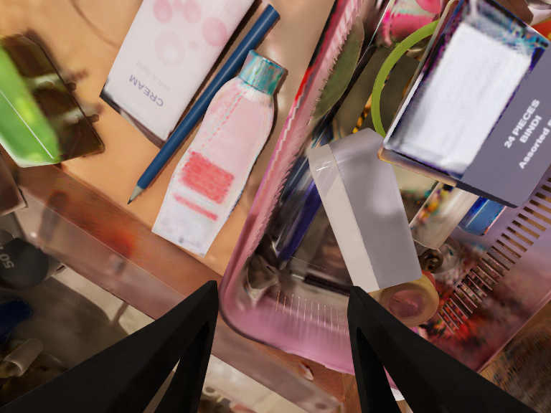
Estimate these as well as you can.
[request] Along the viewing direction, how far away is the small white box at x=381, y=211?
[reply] About 14.8 cm.
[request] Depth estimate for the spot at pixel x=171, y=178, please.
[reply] The depth is 19.3 cm.
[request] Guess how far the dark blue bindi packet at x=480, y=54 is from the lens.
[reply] 12.1 cm.
